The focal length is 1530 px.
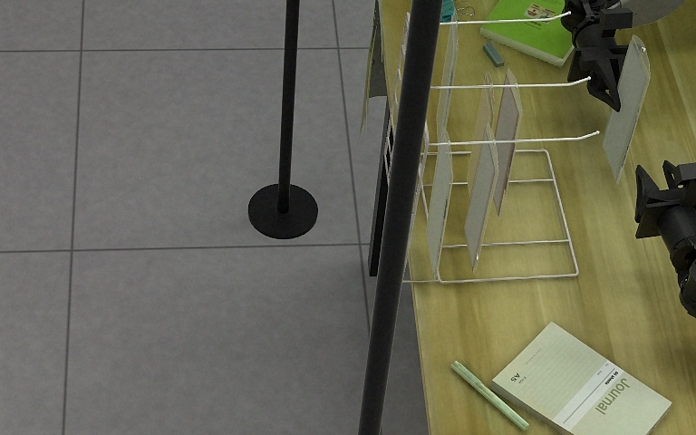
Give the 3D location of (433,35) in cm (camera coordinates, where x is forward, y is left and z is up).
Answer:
(123.9, -6.9, 14.7)

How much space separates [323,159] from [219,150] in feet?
0.75

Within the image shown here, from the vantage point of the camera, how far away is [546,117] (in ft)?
8.07

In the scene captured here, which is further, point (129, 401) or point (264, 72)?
point (264, 72)

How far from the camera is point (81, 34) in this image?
3585mm

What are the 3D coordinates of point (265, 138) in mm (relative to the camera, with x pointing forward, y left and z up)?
(3407, 183, 177)

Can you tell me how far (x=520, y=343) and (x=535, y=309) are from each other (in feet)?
0.22

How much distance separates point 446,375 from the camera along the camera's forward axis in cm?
211.8

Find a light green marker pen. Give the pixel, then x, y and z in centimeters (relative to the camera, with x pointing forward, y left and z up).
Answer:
[525,426], at (205.9, -23.9, -28.1)

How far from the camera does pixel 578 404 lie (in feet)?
6.83

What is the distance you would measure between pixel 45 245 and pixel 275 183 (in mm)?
511

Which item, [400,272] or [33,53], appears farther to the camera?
[33,53]

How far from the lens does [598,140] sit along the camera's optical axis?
95.80 inches

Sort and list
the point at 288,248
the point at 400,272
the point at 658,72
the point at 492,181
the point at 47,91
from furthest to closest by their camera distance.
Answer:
1. the point at 47,91
2. the point at 288,248
3. the point at 658,72
4. the point at 492,181
5. the point at 400,272

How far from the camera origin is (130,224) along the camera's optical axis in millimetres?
3220

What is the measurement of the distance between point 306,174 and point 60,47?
685 mm

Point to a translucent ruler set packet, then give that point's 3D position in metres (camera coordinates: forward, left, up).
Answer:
(490,155), at (2.022, -0.189, 0.082)

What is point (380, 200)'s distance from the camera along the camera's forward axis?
2988mm

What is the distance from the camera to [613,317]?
2203mm

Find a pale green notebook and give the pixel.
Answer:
(588,391)
